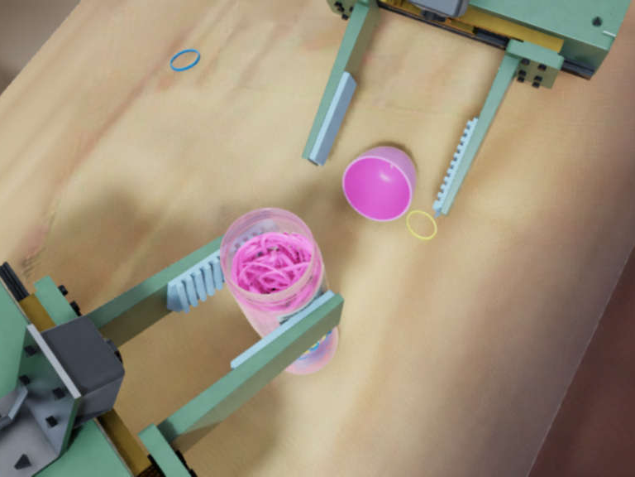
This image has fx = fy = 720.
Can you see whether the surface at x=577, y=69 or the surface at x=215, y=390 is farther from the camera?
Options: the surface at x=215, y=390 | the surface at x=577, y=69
the surface at x=577, y=69
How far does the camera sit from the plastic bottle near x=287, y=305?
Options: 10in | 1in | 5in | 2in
10in
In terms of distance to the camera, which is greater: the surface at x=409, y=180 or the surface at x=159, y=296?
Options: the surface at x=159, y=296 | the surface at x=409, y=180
the surface at x=409, y=180
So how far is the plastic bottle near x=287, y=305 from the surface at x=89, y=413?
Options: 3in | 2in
3in
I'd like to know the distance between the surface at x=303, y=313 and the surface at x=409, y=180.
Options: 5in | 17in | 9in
5in
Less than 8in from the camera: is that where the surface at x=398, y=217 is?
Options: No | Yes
No
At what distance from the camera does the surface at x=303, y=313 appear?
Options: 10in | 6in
10in
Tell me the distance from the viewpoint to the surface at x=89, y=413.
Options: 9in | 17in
9in
